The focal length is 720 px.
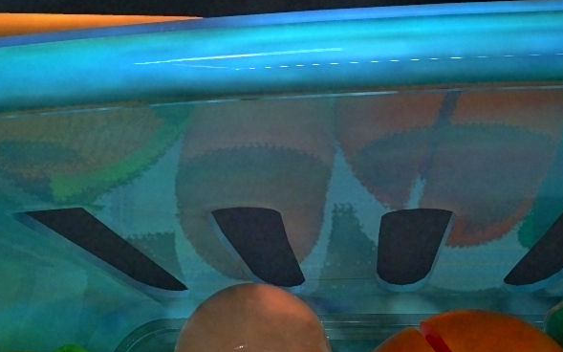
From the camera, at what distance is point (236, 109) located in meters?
0.083

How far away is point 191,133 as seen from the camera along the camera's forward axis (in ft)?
0.295

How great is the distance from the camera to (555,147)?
0.312ft

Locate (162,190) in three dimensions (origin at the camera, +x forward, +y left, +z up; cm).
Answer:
(11.4, 1.9, -0.2)

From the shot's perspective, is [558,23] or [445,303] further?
[445,303]

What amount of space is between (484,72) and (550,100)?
0.034ft

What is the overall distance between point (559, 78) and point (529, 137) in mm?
17

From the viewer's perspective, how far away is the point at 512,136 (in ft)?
0.299

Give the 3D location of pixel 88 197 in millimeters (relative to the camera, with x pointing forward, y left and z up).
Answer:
(117, 31, -3)

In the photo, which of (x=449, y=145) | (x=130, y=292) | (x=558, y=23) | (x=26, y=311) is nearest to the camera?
(x=558, y=23)

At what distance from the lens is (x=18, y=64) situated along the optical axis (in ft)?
0.263

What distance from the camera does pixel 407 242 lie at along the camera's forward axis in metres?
0.203

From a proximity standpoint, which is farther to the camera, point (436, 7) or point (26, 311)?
point (26, 311)

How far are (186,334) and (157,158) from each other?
81 mm

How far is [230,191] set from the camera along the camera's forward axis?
0.116 m

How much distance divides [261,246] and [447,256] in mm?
64

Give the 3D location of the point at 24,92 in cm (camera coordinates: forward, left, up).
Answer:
(8.0, 2.8, 0.9)

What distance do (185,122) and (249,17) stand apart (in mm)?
15

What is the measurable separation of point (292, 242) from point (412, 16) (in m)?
0.080

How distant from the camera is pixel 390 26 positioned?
0.250 ft

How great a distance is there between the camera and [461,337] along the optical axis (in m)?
0.154

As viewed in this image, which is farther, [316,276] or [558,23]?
[316,276]

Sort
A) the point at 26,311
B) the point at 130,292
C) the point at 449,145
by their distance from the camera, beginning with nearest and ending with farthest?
the point at 449,145 < the point at 26,311 < the point at 130,292
